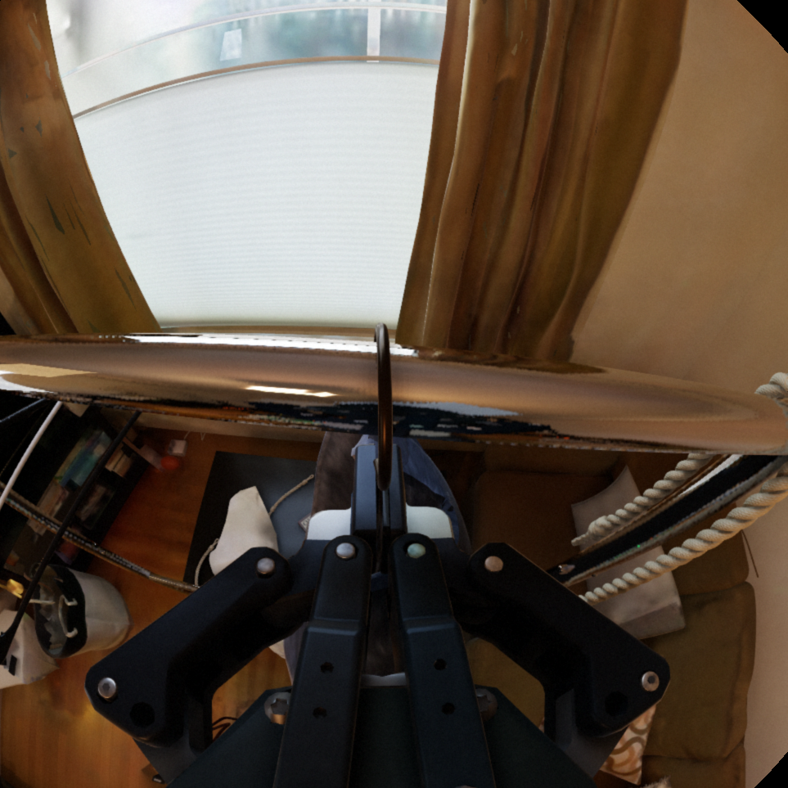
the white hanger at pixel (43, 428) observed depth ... 327 mm
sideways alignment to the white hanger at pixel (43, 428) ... Left 387 mm
